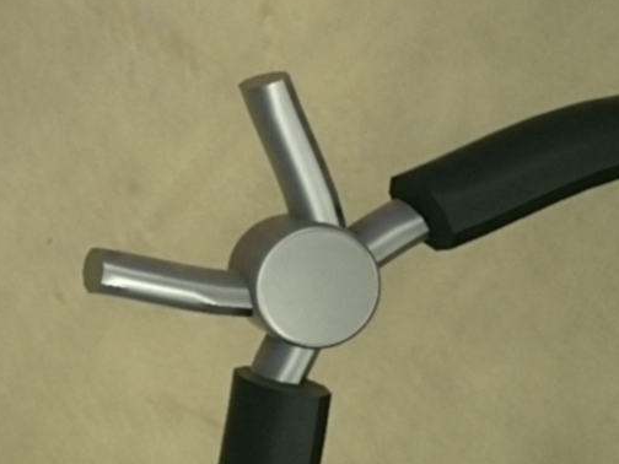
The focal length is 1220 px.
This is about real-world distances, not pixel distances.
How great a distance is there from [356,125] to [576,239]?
0.161 ft

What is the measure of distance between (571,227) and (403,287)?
0.04 meters

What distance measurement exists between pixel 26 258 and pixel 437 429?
0.09 m

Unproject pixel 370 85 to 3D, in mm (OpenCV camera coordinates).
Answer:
(12, -29, 246)

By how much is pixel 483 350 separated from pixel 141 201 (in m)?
0.07

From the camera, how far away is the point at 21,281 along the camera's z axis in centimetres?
24.2

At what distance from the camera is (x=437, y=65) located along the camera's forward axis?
0.25 metres

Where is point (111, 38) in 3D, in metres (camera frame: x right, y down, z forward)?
(-0.040, -0.039, 0.247)

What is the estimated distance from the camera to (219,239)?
24.3 cm

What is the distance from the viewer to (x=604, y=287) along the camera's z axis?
24.2 cm

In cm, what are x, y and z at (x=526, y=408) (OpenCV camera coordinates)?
(4.3, 3.5, 23.9)

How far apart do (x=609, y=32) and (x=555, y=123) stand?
0.11 metres

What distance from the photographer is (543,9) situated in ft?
0.81

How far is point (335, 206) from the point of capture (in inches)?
5.77

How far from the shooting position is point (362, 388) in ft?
0.79

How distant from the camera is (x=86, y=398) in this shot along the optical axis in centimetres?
23.9

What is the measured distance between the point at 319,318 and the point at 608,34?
0.13 meters

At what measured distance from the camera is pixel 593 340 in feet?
0.79
